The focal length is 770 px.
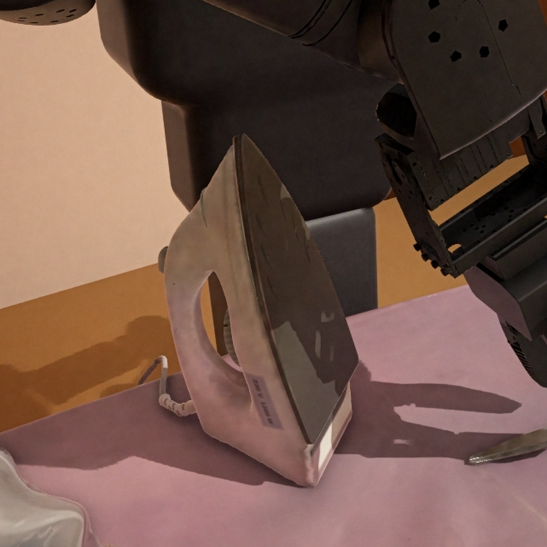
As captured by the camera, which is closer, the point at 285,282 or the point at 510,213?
the point at 510,213

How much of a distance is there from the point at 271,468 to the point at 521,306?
22.7 cm

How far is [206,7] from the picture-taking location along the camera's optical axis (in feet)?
2.125

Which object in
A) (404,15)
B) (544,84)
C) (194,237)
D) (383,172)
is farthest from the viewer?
(383,172)

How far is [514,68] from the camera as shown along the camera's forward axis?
377mm

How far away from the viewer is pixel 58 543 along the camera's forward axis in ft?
1.707

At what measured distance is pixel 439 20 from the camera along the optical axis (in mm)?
356

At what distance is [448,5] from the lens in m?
0.354

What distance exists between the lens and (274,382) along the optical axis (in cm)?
53.2

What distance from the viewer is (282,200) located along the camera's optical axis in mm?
547

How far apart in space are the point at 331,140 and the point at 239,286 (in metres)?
0.308

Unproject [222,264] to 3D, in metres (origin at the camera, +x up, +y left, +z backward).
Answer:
(0.006, 0.035, -0.529)

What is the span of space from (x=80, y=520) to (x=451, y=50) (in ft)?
1.292

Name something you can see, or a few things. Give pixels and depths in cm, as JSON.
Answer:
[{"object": "clothes iron", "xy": [263, 224], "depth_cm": 51.8}]

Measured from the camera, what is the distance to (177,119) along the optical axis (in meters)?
0.772

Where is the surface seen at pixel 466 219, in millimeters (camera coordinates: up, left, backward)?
(35, -127, -512)

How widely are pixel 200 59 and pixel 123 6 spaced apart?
79 millimetres

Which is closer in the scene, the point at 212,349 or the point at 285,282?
the point at 285,282
